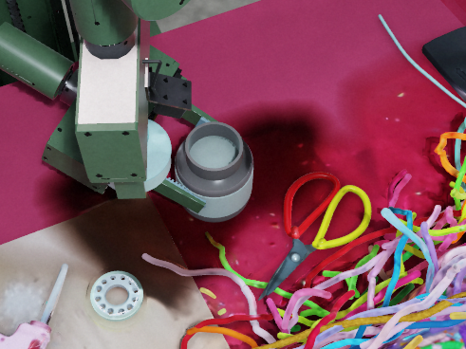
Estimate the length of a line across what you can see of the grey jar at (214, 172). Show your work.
Physical span ~ 10.9 cm
Opposite edges: (214, 121), (214, 222)
Span in pixels = 222 - 121 = 101 px
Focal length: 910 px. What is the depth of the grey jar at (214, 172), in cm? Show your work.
Depth = focal length * physical span / span in pixels = 910 * 10.9 / 101 = 98.2 cm
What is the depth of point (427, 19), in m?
1.077
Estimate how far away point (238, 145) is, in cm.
90.3
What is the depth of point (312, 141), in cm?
100.0
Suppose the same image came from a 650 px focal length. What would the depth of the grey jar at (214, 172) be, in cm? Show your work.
Depth = focal length * physical span / span in pixels = 650 * 10.9 / 101 = 70.1 cm
